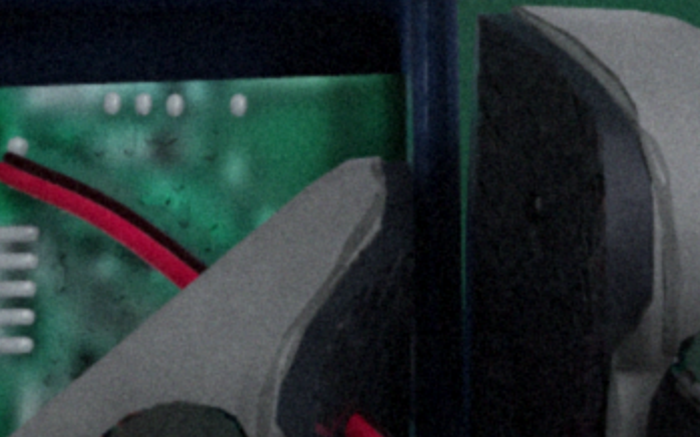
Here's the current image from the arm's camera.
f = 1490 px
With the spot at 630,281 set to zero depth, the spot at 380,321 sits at 0.025 m.
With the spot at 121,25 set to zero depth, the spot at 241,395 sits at -0.065 m.
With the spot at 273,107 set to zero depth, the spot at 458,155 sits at -0.022 m.
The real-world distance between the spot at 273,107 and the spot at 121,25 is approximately 0.028 m.
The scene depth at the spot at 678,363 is 0.073 m.
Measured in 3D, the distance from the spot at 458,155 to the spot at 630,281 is 0.036 m.
